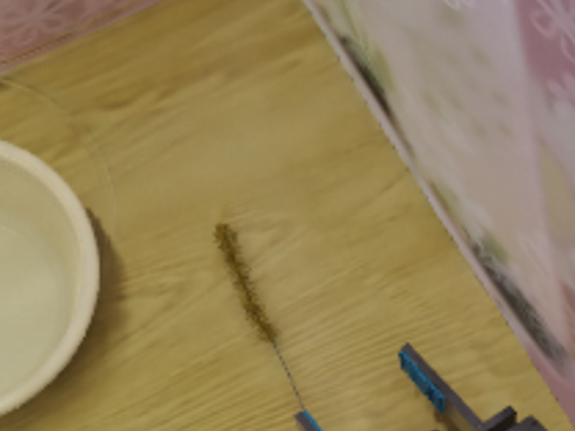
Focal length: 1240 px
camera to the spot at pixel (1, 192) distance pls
around 95.5 cm

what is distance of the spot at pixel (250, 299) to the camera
around 95.5 cm

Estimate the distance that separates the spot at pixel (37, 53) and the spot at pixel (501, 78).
around 44.7 cm

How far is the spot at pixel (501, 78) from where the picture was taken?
around 77.6 cm

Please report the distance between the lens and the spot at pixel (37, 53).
around 105.6 cm

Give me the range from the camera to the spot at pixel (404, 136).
around 104.1 cm

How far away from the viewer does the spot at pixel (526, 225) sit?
around 87.5 cm

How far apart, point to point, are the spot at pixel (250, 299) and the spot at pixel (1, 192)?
around 21.1 cm

